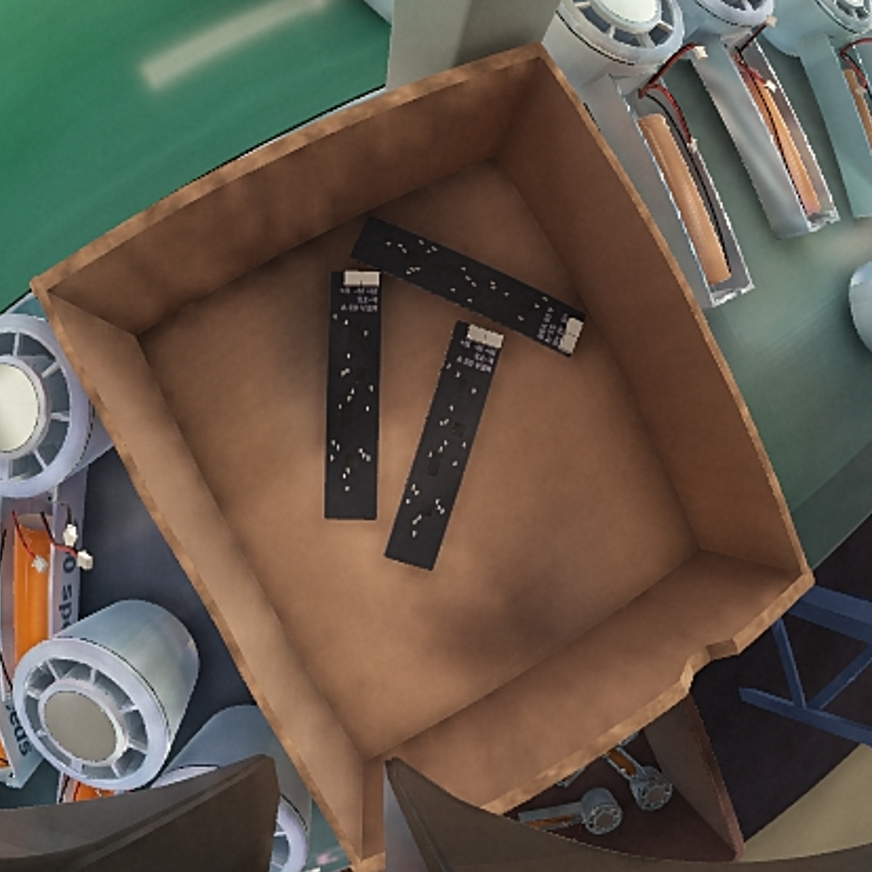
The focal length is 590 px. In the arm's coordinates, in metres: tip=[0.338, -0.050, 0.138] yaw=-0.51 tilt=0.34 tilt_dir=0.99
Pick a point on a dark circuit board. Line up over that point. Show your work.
Dark circuit board: pixel (445, 479)
Going straight down, the gripper lands at: (344, 590)
Offset right in the image: about 0.038 m
Offset up in the image: about 0.042 m
Image right, in the arm's axes = (cos(yaw), sin(yaw)) = (cos(-0.51), sin(-0.51)) = (0.873, -0.488)
Image up, in the arm's axes = (-sin(yaw), cos(yaw)) = (0.488, 0.873)
Move = offset right * image right + offset up * image up = 0.038 * (0.873, -0.488) + 0.042 * (0.488, 0.873) = (0.054, 0.018) m
New position = tip + move = (0.338, -0.050) + (0.054, 0.018) = (0.392, -0.032) m
Distance to move = sqrt(0.054^2 + 0.018^2) = 0.057 m
Lined up before moving (within 0.02 m)? 0.057 >= 0.02, so no
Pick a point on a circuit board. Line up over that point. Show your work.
Circuit board: pixel (361, 371)
Going straight down, the gripper lands at: (344, 590)
Offset right in the image: about 0.006 m
Offset up in the image: about 0.082 m
Image right, in the arm's axes = (cos(yaw), sin(yaw)) = (cos(-0.51), sin(-0.51)) = (0.873, -0.488)
Image up, in the arm's axes = (-sin(yaw), cos(yaw)) = (0.488, 0.873)
Move = offset right * image right + offset up * image up = 0.006 * (0.873, -0.488) + 0.082 * (0.488, 0.873) = (0.045, 0.069) m
New position = tip + move = (0.338, -0.050) + (0.045, 0.069) = (0.383, 0.019) m
Distance to move = sqrt(0.045^2 + 0.069^2) = 0.082 m
Lined up before moving (within 0.02 m)? 0.082 >= 0.02, so no
